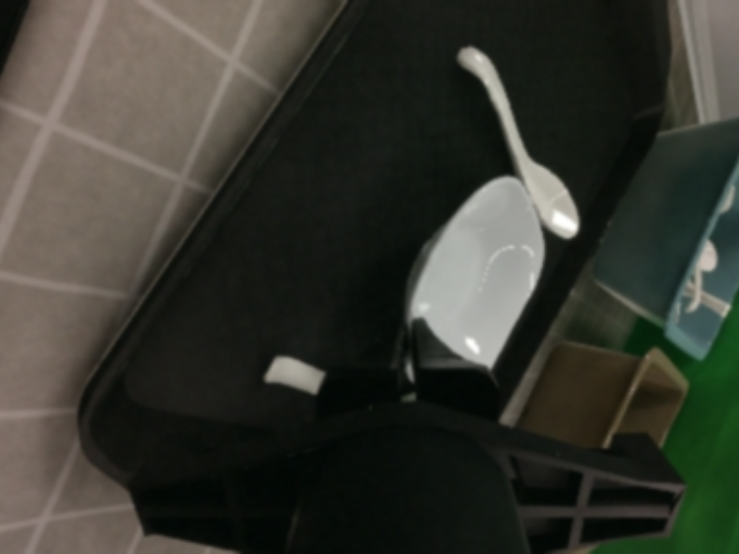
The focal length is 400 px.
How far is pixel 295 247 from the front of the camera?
0.615 feet

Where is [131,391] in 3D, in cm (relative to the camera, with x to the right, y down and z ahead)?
(-9.2, 4.5, 16.7)

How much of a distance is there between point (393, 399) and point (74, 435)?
131 mm

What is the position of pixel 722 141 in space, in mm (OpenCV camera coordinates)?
(314, -120, 320)

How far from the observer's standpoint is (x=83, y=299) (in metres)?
0.15

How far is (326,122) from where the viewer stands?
0.579 ft

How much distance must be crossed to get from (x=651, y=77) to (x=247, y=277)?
1.181 feet

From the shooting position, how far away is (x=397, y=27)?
0.18 metres

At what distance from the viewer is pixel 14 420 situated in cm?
15.3

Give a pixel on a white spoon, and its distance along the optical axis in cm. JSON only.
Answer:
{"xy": [545, 193], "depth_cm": 28.6}

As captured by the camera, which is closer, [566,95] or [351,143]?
[351,143]

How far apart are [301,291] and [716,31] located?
1.474ft

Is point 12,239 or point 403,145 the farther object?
point 403,145

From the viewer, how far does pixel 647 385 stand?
0.52 metres

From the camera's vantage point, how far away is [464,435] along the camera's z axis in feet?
0.31

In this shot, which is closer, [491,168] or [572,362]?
[491,168]

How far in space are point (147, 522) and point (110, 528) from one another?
0.10 meters

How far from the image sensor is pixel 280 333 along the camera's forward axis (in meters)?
0.20
